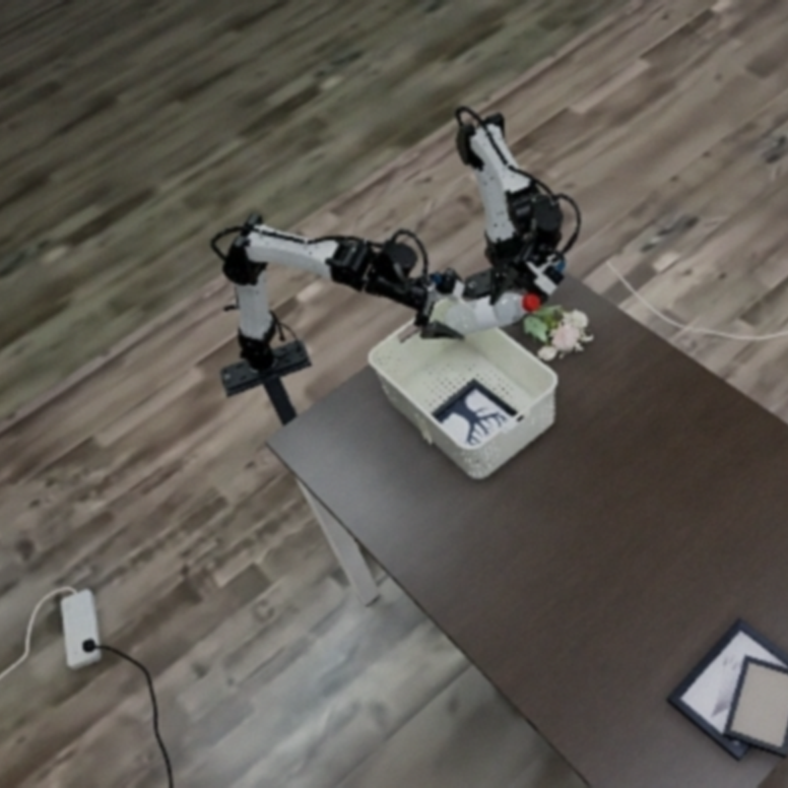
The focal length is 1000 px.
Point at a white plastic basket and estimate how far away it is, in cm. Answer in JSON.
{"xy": [526, 379], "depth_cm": 217.8}
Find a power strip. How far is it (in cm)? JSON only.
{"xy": [87, 639], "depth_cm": 284.8}
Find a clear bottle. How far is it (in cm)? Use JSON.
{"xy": [475, 310], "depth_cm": 196.7}
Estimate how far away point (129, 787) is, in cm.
260.1
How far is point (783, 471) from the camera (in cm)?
201.5
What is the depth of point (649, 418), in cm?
214.0
